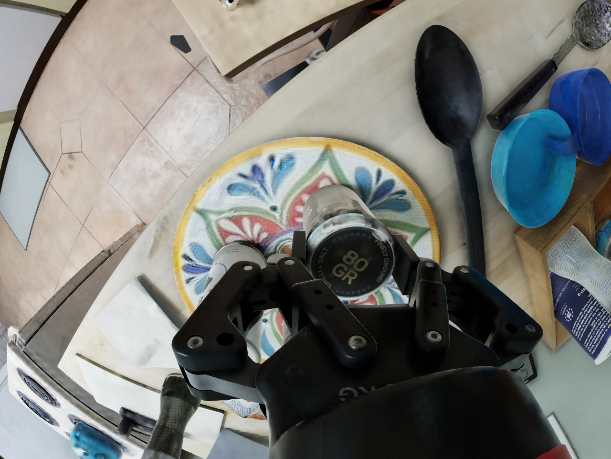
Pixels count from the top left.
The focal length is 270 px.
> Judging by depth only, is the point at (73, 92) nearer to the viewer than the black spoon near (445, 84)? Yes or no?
No
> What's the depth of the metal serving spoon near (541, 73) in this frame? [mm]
163 millimetres
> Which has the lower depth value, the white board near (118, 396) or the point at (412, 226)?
The point at (412, 226)
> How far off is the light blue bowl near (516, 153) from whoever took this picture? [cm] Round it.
21 centimetres
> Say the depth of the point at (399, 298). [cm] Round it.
27 centimetres
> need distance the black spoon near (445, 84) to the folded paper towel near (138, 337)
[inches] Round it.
18 inches
